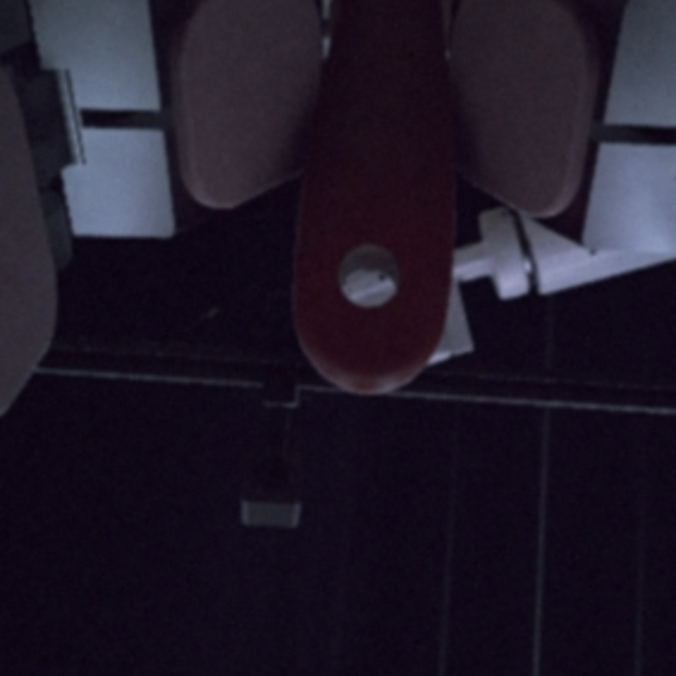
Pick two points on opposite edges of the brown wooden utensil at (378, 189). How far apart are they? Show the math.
Real span ≈ 2.3 cm
Endpoints: (303, 186), (453, 193)
Apparent span = √((453 − 303)² + (193 − 186)²) = 150 px
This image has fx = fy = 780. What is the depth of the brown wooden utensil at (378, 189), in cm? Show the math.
Distance from the camera = focal length × real span / apparent span = 780 × 2.3 / 150 = 12.0 cm
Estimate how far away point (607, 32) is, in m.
0.095
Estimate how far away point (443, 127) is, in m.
0.120
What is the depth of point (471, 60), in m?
0.117
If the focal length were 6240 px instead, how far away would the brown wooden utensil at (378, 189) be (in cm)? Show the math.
Distance from the camera = focal length × real span / apparent span = 6240 × 2.3 / 150 = 95.7 cm
